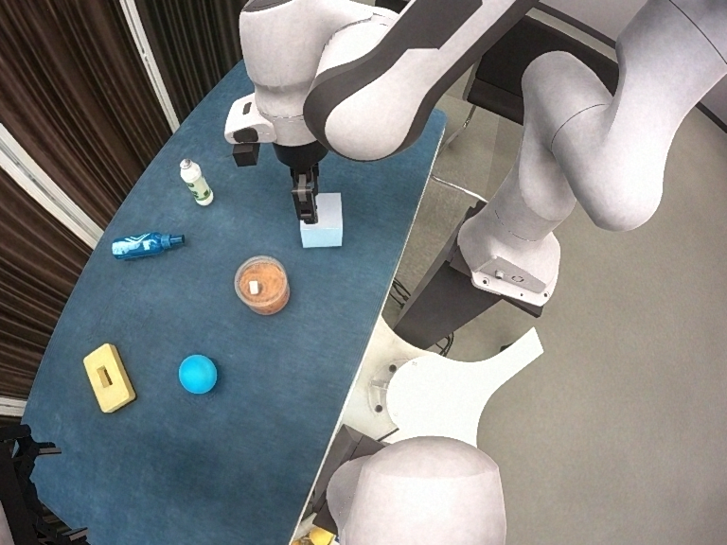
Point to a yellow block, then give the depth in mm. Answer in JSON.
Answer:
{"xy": [114, 382], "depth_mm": 488}

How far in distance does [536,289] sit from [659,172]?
363 mm

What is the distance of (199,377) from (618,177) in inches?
23.58

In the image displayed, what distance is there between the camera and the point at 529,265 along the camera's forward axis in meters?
0.561

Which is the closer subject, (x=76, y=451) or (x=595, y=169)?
(x=595, y=169)

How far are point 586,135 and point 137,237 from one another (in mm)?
713

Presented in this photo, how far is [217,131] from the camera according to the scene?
0.725 m

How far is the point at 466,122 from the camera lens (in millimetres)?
1739

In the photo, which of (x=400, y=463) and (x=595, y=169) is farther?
(x=595, y=169)

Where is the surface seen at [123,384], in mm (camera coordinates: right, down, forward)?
(-405, 189, 490)

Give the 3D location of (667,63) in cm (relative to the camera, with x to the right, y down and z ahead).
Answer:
(28.2, -19.3, 20.4)

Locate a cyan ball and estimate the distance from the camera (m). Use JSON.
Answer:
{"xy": [198, 367], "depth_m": 0.489}

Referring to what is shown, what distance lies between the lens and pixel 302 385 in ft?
1.808

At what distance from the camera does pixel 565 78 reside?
1.080ft

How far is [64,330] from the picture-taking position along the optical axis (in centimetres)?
53.2

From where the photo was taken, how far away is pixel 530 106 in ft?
1.261

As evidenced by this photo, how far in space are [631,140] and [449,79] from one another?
209 millimetres

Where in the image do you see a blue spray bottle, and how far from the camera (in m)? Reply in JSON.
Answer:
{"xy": [150, 246], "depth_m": 0.574}

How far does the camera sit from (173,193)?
65.9 cm
